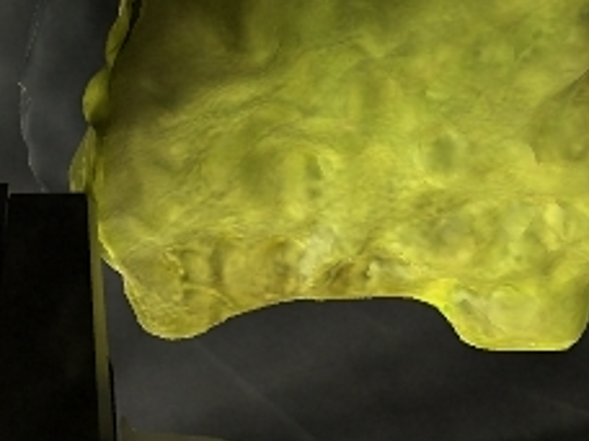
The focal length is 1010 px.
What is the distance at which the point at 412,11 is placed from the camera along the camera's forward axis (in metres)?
0.10

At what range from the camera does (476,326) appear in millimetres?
120

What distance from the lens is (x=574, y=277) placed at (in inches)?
4.59

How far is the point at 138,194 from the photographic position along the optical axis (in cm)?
10.2

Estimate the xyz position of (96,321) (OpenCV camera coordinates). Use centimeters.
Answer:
(-1.4, 0.7, 7.1)

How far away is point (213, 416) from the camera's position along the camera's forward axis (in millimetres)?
170

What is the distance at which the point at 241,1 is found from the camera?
3.50 inches

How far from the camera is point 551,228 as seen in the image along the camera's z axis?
0.365ft

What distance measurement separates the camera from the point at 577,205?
10.9 centimetres

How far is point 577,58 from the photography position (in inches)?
3.81

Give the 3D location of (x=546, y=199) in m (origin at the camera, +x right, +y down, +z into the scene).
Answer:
(0.025, -0.002, 0.110)
